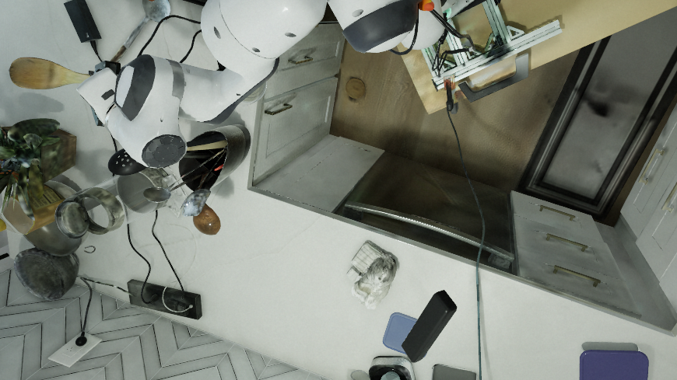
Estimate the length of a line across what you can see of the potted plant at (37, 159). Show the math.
Actual size ≈ 25.1 cm
Edges: (37, 118), (37, 199)
Size in pixels = 199 − 118 = 81 px
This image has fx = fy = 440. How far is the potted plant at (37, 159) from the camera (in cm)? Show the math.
Distance = focal length × actual size ÷ size in pixels = 440 × 25.1 ÷ 81 = 136.3 cm
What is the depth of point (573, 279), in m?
1.401
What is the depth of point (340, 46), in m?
1.875
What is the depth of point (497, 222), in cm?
168.1
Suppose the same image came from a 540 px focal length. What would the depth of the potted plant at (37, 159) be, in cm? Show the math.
Distance = focal length × actual size ÷ size in pixels = 540 × 25.1 ÷ 81 = 167.3 cm
